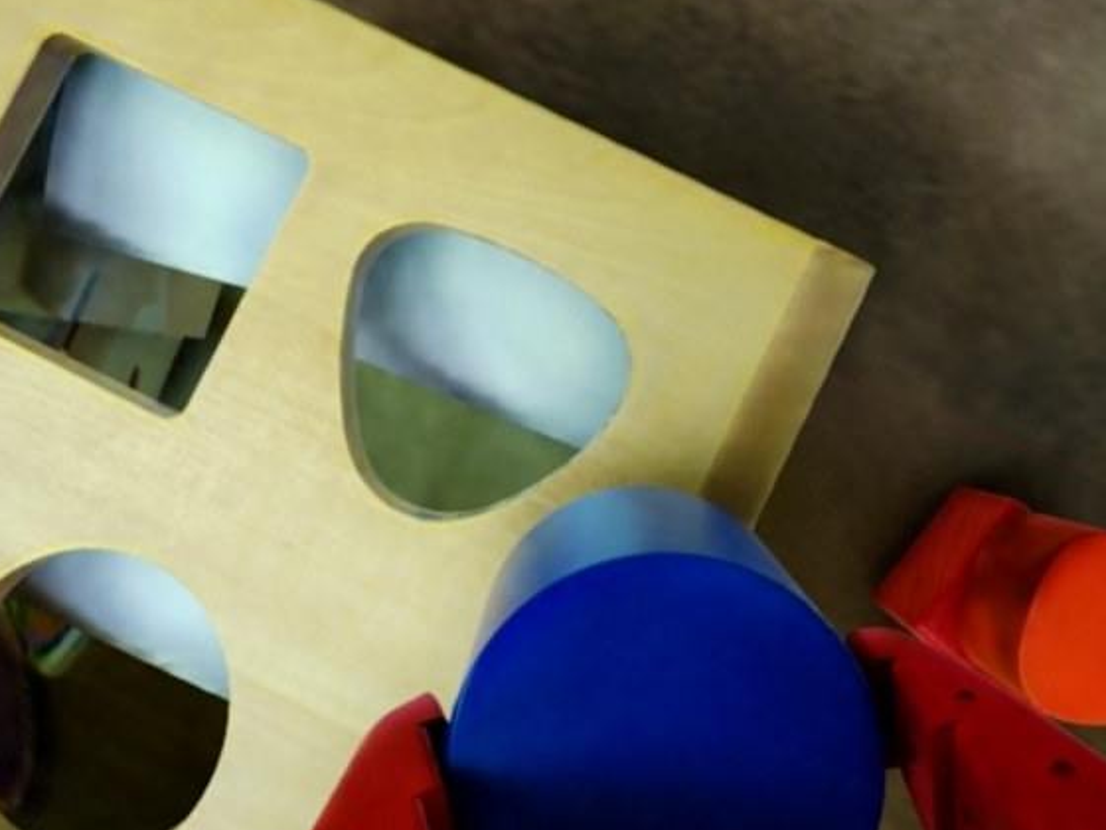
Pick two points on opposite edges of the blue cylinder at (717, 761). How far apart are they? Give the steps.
Physical size ≈ 3.6 cm
Opposite edges: (460, 682), (880, 812)
Size in the image = √((880 - 460)² + (812 - 682)²) = 440 px
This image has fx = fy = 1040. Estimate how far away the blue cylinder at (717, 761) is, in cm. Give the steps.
Distance from the camera = focal length × physical size / size in the image = 1040 × 3.6 / 440 = 8.5 cm
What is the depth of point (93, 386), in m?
0.14
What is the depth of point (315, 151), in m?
0.14
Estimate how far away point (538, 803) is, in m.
0.09
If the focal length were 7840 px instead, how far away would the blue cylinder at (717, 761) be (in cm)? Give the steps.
Distance from the camera = focal length × physical size / size in the image = 7840 × 3.6 / 440 = 64.1 cm
